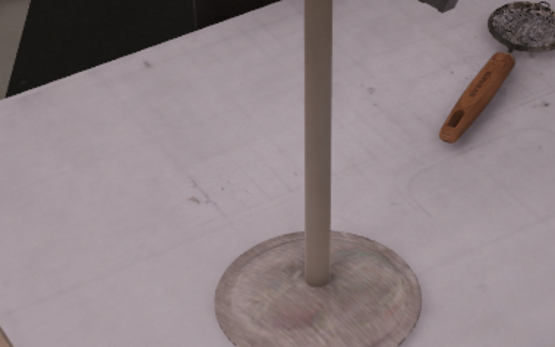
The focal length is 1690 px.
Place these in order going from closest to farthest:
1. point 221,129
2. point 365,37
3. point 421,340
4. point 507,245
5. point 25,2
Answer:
point 421,340 → point 507,245 → point 221,129 → point 365,37 → point 25,2

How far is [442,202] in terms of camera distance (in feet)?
4.251

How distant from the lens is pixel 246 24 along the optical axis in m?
1.496

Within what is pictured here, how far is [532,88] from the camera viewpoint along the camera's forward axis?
1407 millimetres

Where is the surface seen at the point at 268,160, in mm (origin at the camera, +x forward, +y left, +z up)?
(1343, 7, 10)

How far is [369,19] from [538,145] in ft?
0.738

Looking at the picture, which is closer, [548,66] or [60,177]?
[60,177]

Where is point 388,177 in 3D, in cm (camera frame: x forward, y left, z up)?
(132.1, -8.7, -0.3)

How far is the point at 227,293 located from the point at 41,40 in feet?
2.282

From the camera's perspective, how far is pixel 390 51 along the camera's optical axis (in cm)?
145.5

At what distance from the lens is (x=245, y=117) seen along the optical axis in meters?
1.388

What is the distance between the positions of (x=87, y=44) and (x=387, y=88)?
1.685ft

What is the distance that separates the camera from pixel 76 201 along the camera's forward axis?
1.311 metres

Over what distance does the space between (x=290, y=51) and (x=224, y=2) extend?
0.135m

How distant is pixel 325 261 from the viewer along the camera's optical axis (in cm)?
118.2

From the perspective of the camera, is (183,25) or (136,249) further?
(183,25)

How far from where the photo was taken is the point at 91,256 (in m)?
1.259
